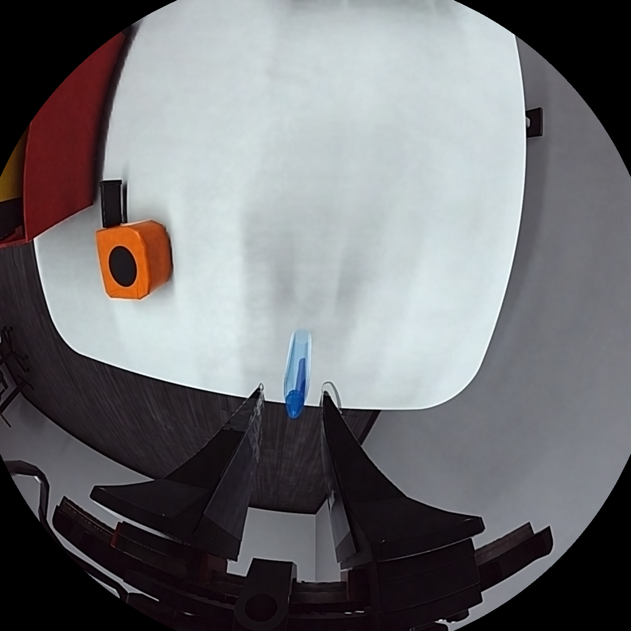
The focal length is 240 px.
Sideways distance, fingertips to the tape measure? Answer: From here, 91 mm to the left.
Give the straight-line distance between point (411, 86) and the tool tip. Answer: The fingertips are 184 mm from point (411, 86).
In the end effector's frame, what is the left/right and up/down move toward point (412, 303)? Answer: Approximately 74 mm to the right and 24 mm up.
What's the camera's distance to the tape measure? Answer: Estimated at 101 mm.
Along the line the hand is pointing, how far ahead of the fingertips does point (412, 303) lie? Answer: Point (412, 303): 54 mm.
